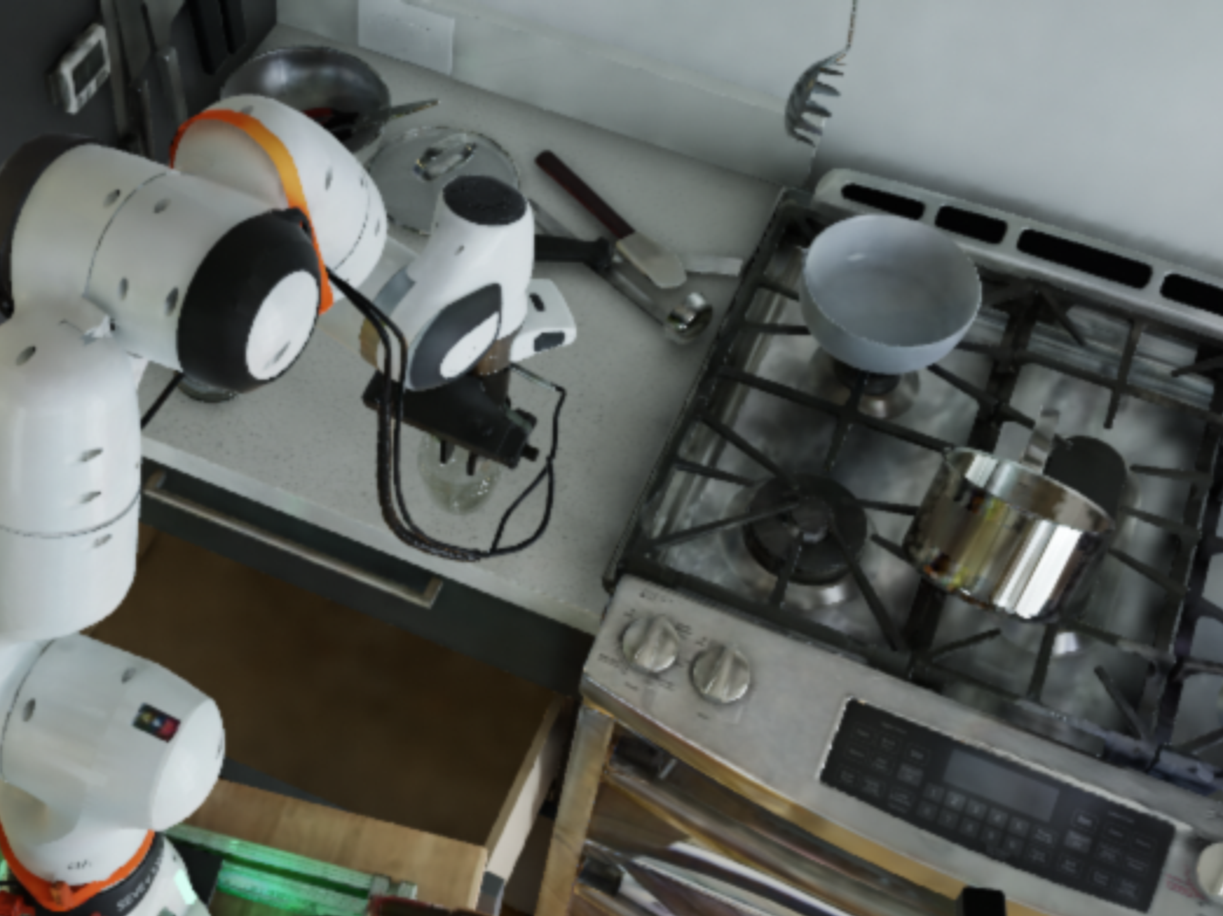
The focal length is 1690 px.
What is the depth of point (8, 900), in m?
1.28
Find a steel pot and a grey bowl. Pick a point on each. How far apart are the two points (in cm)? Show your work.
Steel pot: at (1015, 572), depth: about 146.9 cm
Grey bowl: at (856, 282), depth: about 177.8 cm
Offset across the image: about 29.8 cm
Depth offset = 177.8 - 146.9 = 30.9 cm
Straight-line distance = sqrt(offset across the image^2 + depth offset^2) = sqrt(29.8^2 + 30.9^2) = 42.9 cm
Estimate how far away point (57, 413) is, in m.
0.95
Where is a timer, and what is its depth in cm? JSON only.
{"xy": [83, 64], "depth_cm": 164.2}
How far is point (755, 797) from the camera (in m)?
1.54
